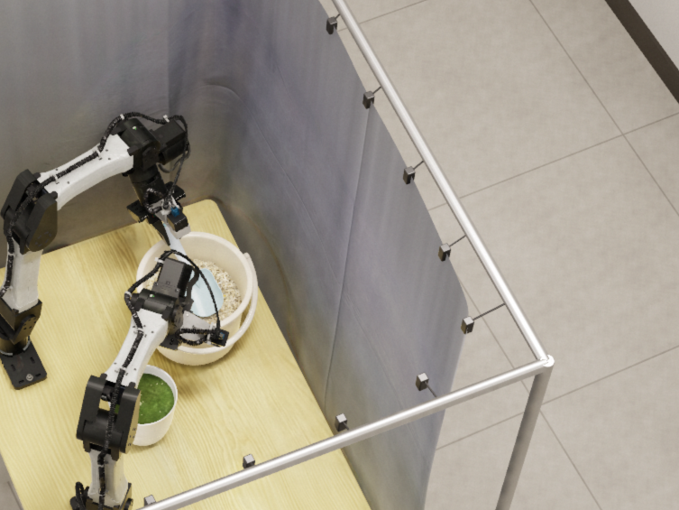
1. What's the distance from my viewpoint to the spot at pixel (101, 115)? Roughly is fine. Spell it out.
three hundred ninety-seven centimetres
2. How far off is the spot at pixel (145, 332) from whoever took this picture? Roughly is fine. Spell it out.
three hundred seventy-two centimetres
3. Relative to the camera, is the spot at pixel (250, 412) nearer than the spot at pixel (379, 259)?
no
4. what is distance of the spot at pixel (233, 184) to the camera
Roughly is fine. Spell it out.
four hundred thirty-one centimetres
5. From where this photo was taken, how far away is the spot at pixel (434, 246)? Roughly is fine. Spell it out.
three hundred twenty-eight centimetres
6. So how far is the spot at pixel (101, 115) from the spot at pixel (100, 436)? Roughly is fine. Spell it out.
sixty-six centimetres
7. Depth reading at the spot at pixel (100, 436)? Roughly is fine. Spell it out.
three hundred sixty-five centimetres
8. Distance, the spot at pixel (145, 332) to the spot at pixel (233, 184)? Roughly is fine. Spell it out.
sixty-six centimetres
